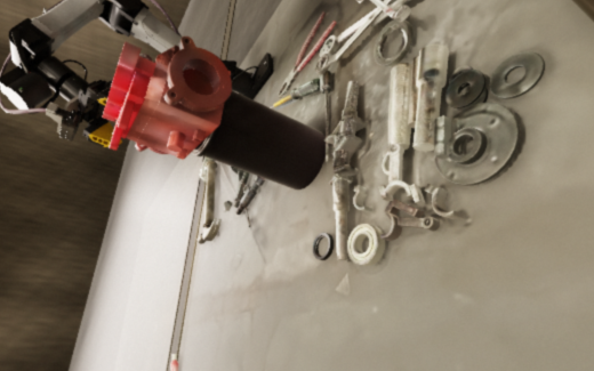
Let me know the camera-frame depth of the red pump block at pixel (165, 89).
44.7 cm
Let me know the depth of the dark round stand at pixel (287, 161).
58.7 cm
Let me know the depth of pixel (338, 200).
50.6 cm
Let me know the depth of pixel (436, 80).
43.9 cm
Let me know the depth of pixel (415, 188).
42.4 cm
